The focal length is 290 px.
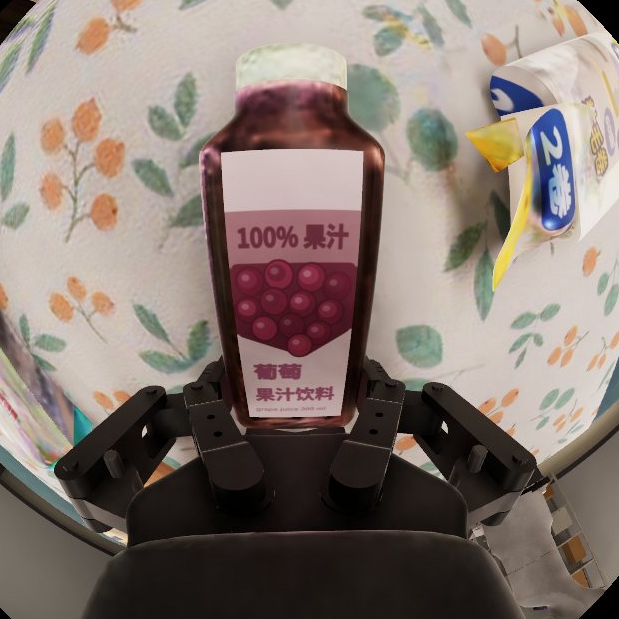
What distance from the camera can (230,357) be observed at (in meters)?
0.113

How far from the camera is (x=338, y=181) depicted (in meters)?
0.083

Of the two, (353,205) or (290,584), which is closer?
(290,584)

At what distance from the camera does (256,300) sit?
100mm

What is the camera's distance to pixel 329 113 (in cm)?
7.5

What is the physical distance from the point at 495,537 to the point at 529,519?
7.5 centimetres

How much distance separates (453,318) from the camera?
0.163m

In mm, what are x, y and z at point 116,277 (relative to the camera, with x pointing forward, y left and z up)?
(135, 107, 18)

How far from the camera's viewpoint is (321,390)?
123 mm

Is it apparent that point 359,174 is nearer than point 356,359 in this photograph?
Yes

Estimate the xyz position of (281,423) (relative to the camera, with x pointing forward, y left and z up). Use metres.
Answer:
(0.132, 0.013, -0.055)

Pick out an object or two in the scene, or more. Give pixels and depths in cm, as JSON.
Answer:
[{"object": "dark purple juice bottle", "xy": [286, 155], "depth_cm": 7.8}, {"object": "white garbage bag rolls", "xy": [557, 159], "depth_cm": 7.7}]

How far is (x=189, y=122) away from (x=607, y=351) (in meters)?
0.442

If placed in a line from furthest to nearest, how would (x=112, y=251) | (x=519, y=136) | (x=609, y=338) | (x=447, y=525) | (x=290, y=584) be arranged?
1. (x=609, y=338)
2. (x=112, y=251)
3. (x=519, y=136)
4. (x=447, y=525)
5. (x=290, y=584)

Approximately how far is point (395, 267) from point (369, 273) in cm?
5.3

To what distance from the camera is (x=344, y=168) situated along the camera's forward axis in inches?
3.18

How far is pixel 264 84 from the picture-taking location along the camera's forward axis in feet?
0.222
